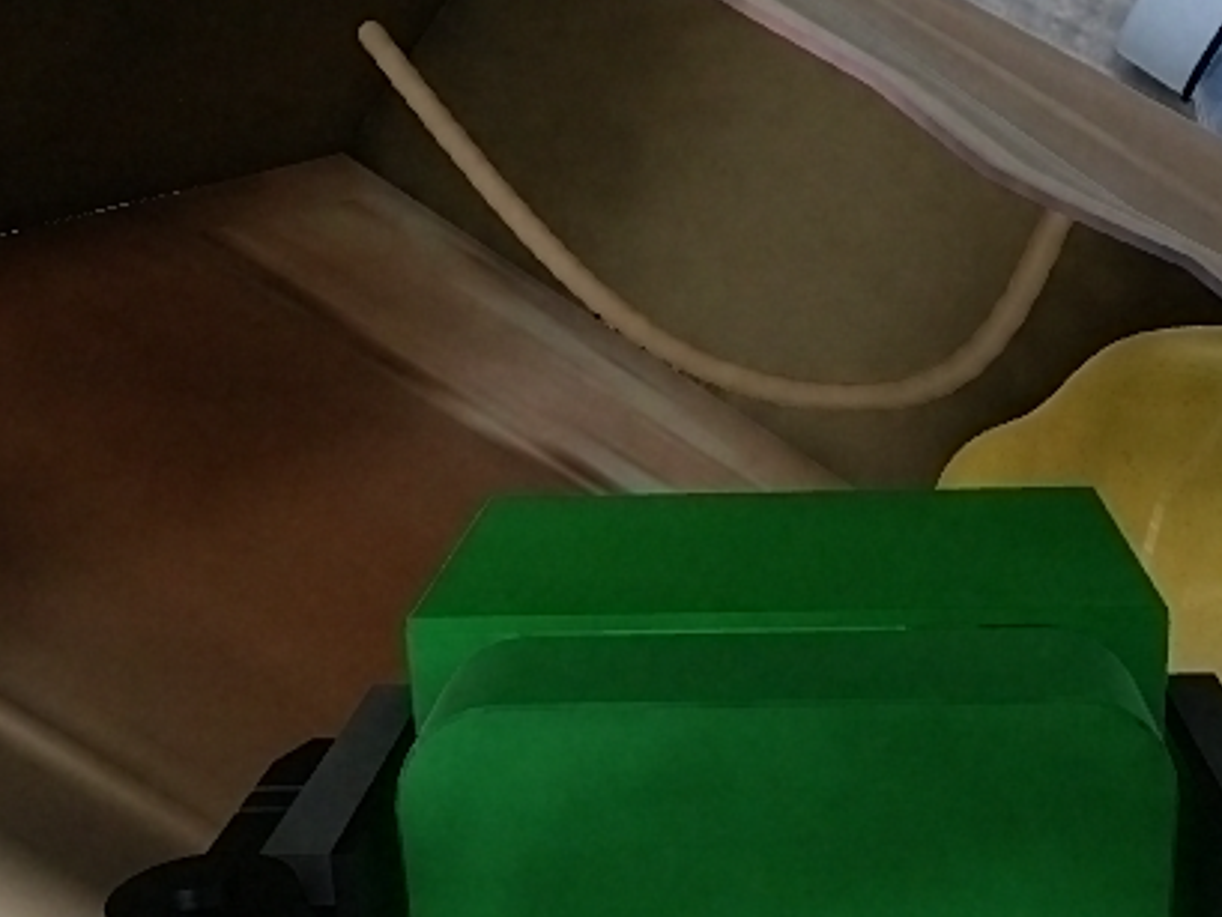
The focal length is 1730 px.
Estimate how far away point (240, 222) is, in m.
0.387
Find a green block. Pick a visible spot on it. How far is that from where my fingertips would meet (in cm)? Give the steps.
Where the fingertips would meet: at (792, 786), depth ≈ 15.6 cm
Green block: at (631, 882), depth ≈ 12.7 cm
Forward = object depth - fingertip depth = 12.7 - 15.6 = -2.9 cm
Right of the fingertips ≈ -1.2 cm
Down from the fingertips ≈ 0.5 cm
Total distance = √(forward² + right² + down²) = √((-2.9)² + (-1.2)² + 0.5²) = 3.2 cm
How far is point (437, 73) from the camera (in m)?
0.440
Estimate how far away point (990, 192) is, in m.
0.412
